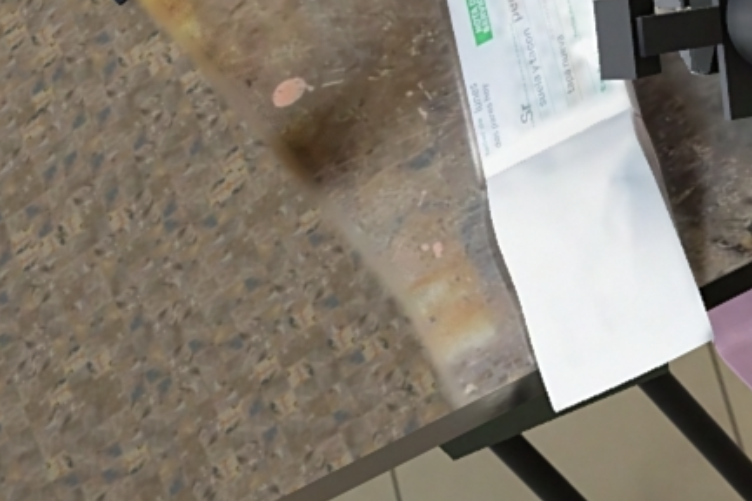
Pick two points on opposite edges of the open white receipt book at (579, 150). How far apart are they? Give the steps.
Physical size ≈ 9.9 cm
Edges: (486, 180), (646, 130)
Apparent size = √((646 − 486)² + (180 − 130)²) = 168 px
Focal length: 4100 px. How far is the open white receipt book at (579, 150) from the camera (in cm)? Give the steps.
Depth = focal length × physical size / apparent size = 4100 × 9.9 / 168 = 241.6 cm
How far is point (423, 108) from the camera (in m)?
2.42
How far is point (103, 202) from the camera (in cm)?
249.7
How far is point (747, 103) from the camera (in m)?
2.15
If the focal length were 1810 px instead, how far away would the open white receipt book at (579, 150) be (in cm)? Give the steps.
Depth = focal length × physical size / apparent size = 1810 × 9.9 / 168 = 106.7 cm
